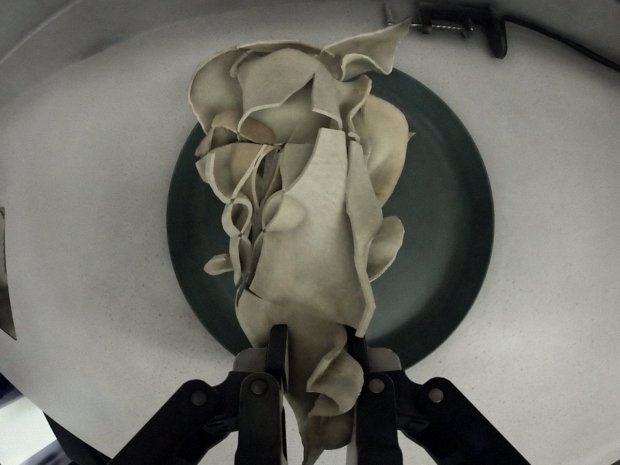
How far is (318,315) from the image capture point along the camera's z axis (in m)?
0.096

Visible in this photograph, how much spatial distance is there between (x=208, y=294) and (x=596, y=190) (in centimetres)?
39.6

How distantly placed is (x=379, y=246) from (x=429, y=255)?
11.4cm

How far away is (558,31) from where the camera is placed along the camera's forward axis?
16.9 cm

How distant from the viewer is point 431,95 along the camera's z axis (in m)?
0.179

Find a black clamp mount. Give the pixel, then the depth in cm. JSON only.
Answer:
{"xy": [441, 12], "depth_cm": 19.3}

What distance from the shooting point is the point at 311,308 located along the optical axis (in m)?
0.097

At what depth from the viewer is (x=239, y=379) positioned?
82 mm

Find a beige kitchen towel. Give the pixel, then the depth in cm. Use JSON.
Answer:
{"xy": [305, 219], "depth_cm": 9.5}

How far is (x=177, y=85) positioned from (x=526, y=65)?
35.8cm

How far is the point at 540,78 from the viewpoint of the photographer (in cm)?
19.4

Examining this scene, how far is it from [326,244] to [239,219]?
3.8 cm

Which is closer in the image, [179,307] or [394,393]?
[394,393]

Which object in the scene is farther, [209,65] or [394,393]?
[209,65]

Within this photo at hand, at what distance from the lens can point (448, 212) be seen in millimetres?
206

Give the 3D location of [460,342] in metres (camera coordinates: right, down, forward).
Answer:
(0.133, 0.097, 0.215)

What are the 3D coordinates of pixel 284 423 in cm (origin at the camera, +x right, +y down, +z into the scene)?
(-0.9, 6.7, 8.5)

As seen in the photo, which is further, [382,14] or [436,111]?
[382,14]

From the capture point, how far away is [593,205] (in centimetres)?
19.0
